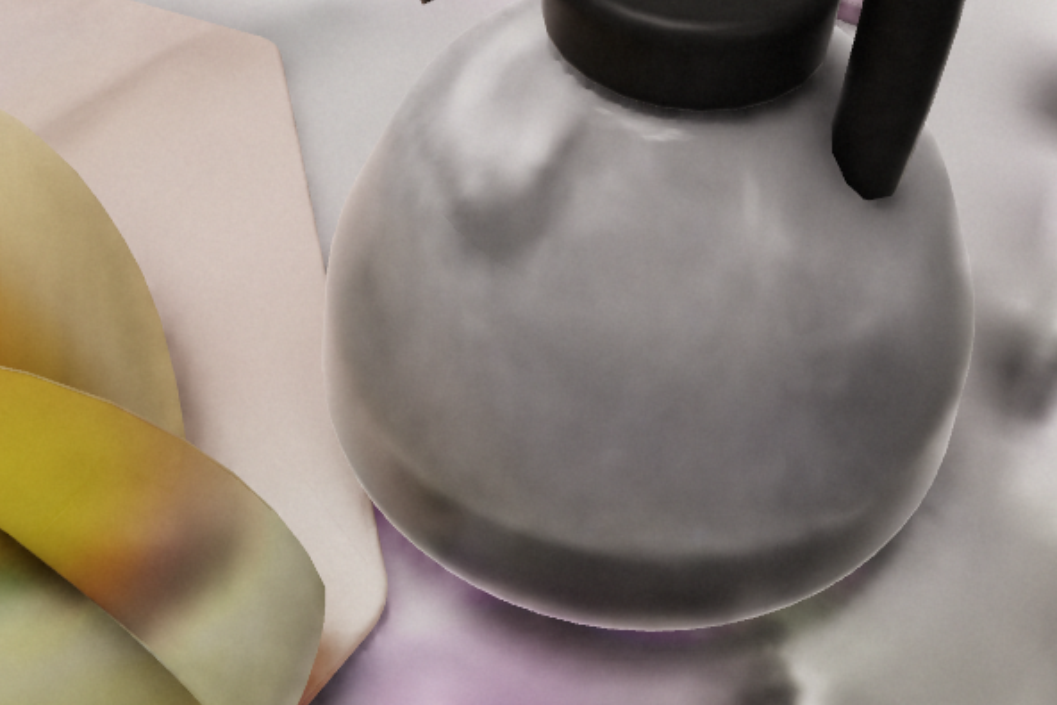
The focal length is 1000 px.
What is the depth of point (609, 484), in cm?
14.1
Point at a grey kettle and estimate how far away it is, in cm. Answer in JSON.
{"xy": [732, 363], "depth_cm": 13.5}
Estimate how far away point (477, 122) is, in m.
0.14
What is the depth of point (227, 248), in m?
0.23
